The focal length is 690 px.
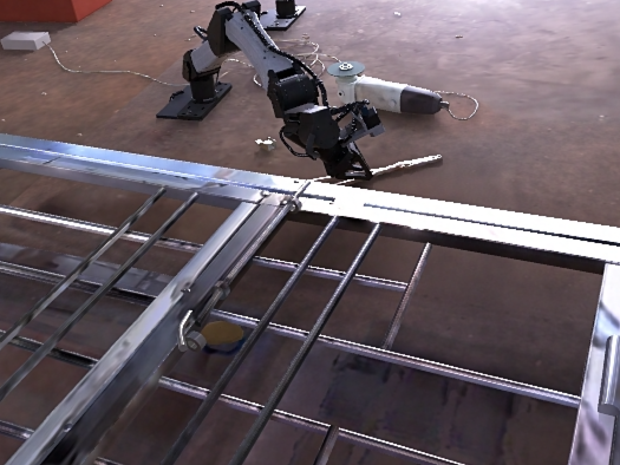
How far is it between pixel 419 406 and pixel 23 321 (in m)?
0.55

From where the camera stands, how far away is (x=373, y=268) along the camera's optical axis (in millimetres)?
1180

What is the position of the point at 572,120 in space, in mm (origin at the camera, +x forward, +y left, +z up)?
(1526, -576, 245)

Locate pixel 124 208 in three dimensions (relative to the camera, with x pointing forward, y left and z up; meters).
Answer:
(1.414, 0.381, 0.050)

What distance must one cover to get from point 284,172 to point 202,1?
131.5cm

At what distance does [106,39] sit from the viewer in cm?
228.0

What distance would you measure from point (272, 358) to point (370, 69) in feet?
3.53

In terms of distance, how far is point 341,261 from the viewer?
120.5cm

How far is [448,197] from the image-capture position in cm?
133.2

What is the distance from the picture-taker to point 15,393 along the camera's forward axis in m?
1.02

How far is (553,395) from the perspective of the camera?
0.77 meters

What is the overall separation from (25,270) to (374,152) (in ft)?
2.51

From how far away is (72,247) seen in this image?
1317 millimetres

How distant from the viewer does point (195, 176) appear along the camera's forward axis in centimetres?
121.9

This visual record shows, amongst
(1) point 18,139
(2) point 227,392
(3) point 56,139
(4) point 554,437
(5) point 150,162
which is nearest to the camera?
(4) point 554,437

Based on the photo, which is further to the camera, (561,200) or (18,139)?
(18,139)

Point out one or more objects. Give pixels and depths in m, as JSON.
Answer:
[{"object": "white angle grinder", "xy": [423, 105], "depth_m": 1.585}, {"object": "silver metal window grille", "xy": [612, 391], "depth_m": 0.727}]

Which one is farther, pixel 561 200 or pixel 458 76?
pixel 458 76
